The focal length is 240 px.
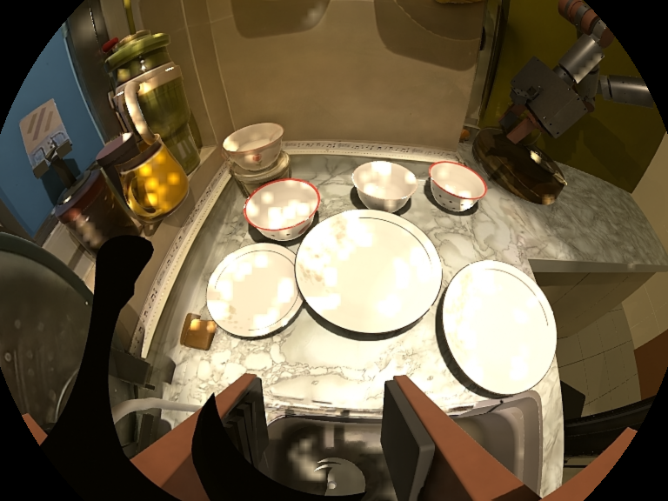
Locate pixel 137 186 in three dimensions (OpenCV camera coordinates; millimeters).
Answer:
(-236, -77, 220)

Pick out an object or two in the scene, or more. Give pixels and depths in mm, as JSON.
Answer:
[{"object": "red rimmed bowl", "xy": [286, 210], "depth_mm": 418}, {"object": "yellow mug", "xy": [148, 175], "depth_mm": 221}, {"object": "green tumbler", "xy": [156, 98], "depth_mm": 212}, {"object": "dark brown rounded slab", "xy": [504, 156], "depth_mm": 449}, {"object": "small white plate", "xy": [265, 300], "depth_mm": 323}]

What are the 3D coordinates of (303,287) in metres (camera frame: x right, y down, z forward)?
(-0.039, 0.046, 0.300)

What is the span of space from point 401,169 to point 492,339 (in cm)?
32.0

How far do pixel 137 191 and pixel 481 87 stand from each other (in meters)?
0.802

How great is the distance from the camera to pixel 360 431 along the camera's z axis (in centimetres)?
31.9

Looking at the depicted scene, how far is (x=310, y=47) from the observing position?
307 millimetres

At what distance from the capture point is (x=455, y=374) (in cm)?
25.1

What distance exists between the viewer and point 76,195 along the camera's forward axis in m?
0.152

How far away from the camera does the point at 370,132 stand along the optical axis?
43.4 centimetres

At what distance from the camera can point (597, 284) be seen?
1.469 feet

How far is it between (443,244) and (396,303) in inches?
5.67

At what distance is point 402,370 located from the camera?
0.262 meters

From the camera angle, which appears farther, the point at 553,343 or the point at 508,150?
the point at 508,150

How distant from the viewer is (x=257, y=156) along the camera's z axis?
0.361 m

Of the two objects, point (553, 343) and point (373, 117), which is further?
point (373, 117)

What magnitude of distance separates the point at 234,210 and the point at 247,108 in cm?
20.6

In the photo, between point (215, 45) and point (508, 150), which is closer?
point (215, 45)
